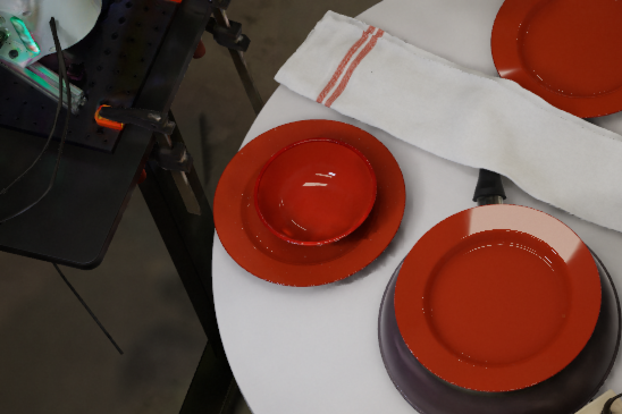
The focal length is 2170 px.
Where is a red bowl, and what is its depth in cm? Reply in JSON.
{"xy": [318, 191], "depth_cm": 290.9}
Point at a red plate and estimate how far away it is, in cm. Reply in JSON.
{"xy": [521, 301], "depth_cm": 272.4}
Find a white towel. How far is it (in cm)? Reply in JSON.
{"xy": [395, 82], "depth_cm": 297.5}
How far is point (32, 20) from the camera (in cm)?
276.4
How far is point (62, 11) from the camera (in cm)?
278.0
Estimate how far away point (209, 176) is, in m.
3.816
